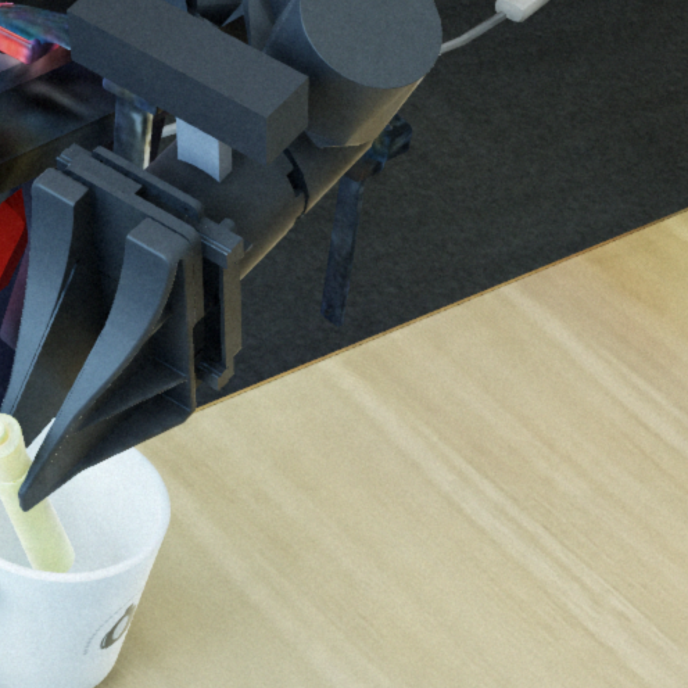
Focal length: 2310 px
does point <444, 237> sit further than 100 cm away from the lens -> yes
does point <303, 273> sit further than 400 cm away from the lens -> no
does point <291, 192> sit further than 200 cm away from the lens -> no
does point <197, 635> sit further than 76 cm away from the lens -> yes
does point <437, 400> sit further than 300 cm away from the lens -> no
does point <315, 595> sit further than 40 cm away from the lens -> yes
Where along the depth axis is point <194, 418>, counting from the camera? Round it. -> Its depth is about 113 cm.
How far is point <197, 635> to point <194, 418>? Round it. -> Somewhere around 15 cm.
